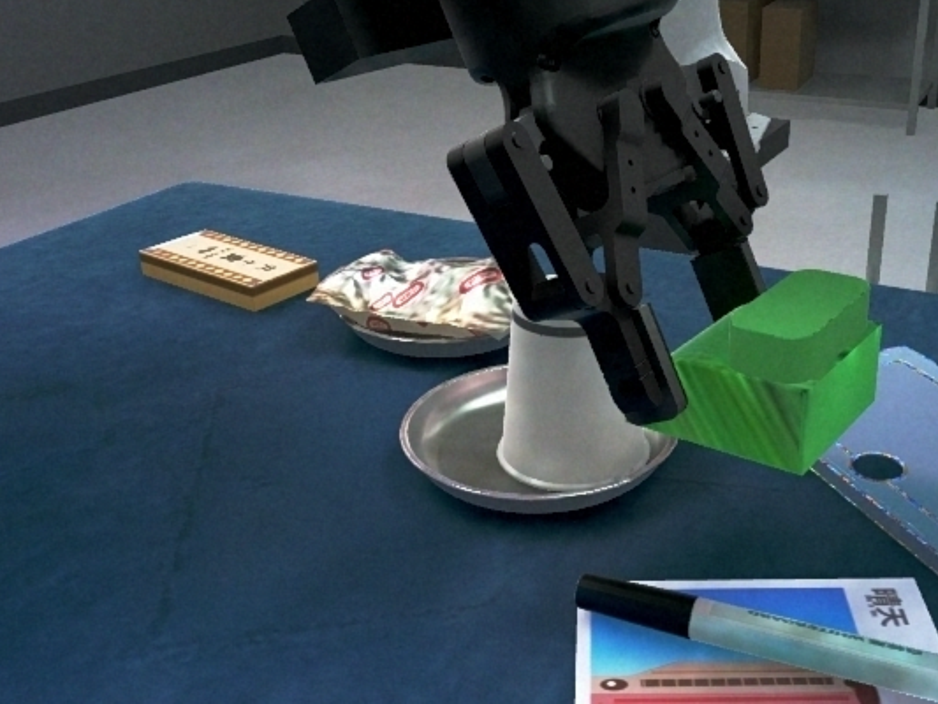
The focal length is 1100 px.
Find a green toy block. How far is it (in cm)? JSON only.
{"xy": [815, 379], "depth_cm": 33.5}
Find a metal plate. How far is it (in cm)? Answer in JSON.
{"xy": [396, 340], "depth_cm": 63.0}
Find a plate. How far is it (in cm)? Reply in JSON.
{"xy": [437, 442], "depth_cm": 55.4}
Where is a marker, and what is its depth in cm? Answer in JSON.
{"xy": [764, 627], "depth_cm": 40.0}
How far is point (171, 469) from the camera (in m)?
0.539
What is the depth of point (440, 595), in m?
0.447
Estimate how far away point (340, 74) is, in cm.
38.0
